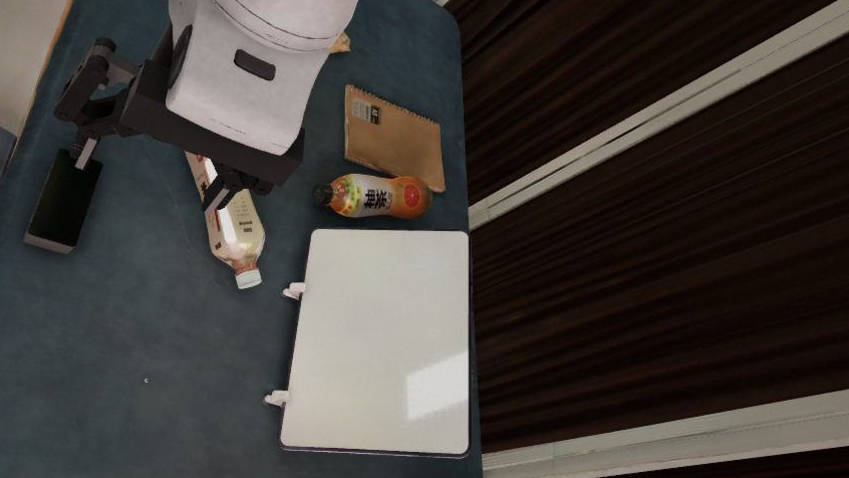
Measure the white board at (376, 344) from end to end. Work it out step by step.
True size ~ 29.6 cm
Edges: (373, 453), (380, 228)
Size in pixels = sqrt((380 - 373)**2 + (453 - 228)**2) = 225 px
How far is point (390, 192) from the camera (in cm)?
99.4
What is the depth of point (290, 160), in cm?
34.7
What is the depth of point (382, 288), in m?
0.853
